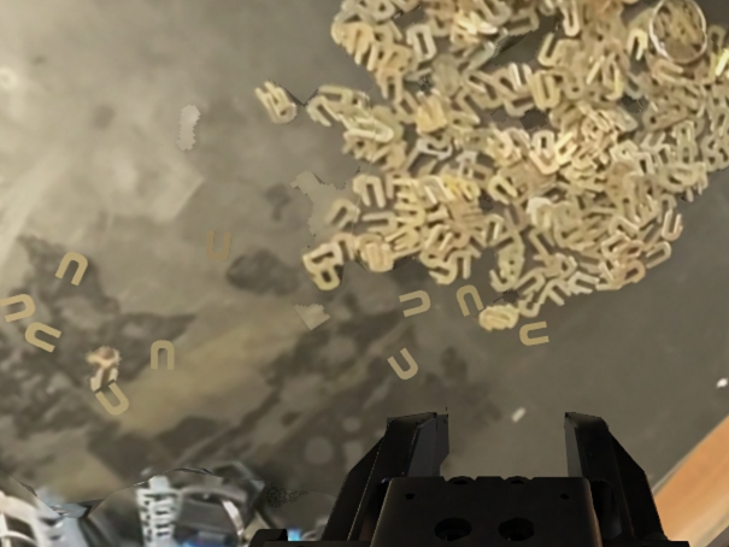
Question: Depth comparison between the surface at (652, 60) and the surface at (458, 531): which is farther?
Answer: The surface at (652, 60).

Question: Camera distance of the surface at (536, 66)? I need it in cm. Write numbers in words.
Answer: Twenty-five centimetres.

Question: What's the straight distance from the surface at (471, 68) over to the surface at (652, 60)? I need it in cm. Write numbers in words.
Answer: Seven centimetres.

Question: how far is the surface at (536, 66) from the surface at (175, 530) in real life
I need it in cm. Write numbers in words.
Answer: Twenty-one centimetres.

